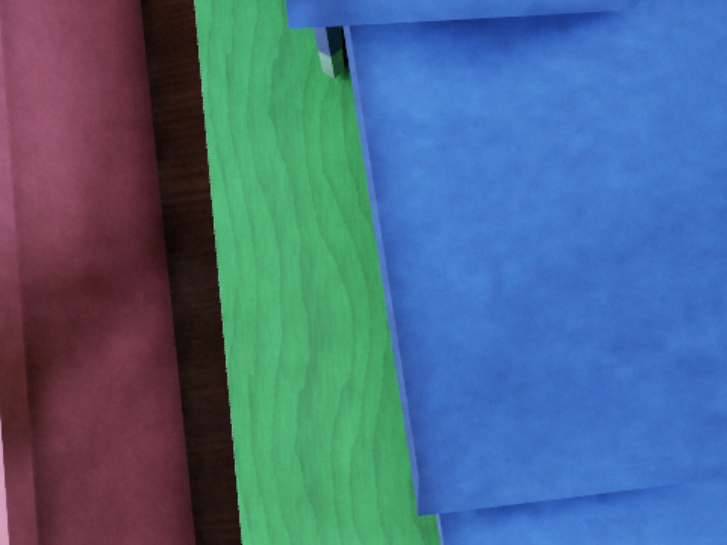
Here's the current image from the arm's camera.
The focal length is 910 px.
Prompt: I'd like the distance from the camera to point [197, 442]. In metres, please. Tell me briefly.
Response: Looking through the camera, point [197, 442] is about 0.269 m away.

Prompt: Looking at this photo, is point [346, 206] or point [579, 509] farther from where the picture was taken? Tell me briefly.
Response: Between point [346, 206] and point [579, 509], the object deeper in the scene is point [346, 206].

Prompt: Does the gap between the lens and point [35, 103] exceed 0.1 m?
Response: yes

